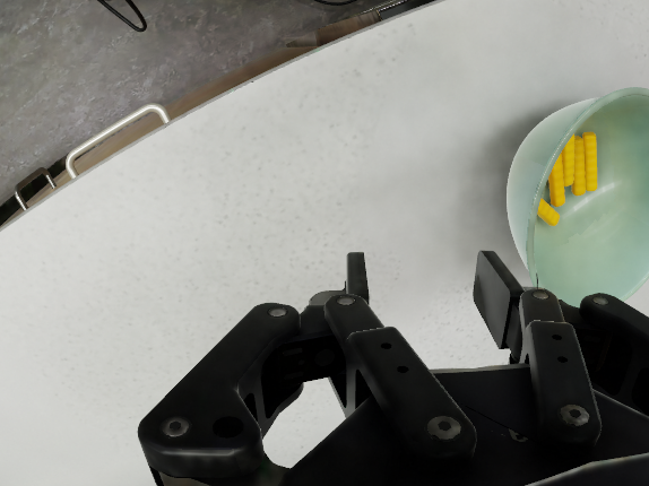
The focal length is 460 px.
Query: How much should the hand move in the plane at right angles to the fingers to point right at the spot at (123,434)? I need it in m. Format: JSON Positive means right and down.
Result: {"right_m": -0.226, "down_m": 0.213}
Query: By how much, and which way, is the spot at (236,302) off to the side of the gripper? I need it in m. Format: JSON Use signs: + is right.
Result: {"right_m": -0.107}
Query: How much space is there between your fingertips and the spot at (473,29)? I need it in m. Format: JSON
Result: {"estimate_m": 0.201}
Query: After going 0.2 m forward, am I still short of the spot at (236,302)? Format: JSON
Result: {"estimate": false}
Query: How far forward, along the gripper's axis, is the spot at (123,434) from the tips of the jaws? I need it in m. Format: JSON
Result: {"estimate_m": 0.109}
